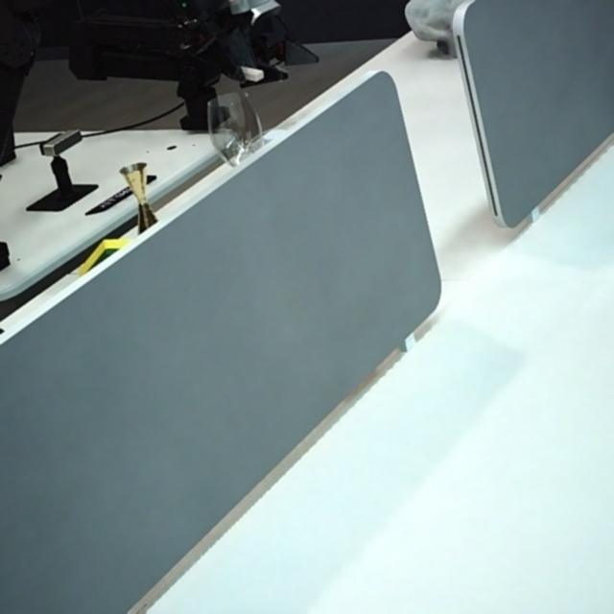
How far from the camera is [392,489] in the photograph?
192.1 cm

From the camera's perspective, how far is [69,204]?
3074 millimetres

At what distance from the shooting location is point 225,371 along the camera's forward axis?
1.908 meters

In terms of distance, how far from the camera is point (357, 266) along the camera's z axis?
2.127m

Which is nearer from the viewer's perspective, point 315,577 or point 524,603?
point 524,603

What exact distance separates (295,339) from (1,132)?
90.6cm

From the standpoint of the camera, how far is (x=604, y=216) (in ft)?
8.190

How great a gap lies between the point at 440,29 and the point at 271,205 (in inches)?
57.55

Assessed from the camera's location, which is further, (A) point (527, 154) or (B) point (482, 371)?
(A) point (527, 154)

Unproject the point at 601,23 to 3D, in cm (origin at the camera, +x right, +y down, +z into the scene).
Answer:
(44.1, -42.5, 270.7)

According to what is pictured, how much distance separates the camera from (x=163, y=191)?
3101 mm

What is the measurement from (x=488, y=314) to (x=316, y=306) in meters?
0.317

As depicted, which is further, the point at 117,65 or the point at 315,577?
the point at 117,65

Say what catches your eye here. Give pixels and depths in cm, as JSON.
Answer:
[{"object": "clear wine glass", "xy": [231, 144], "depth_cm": 269.6}, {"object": "double-cone jigger", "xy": [136, 172], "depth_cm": 274.6}]

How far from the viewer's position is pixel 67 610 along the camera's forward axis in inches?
66.90

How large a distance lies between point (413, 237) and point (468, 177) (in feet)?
1.811

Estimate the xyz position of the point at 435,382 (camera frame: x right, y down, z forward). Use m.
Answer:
(0.152, 0.089, 2.137)

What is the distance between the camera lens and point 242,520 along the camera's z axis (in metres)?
1.933
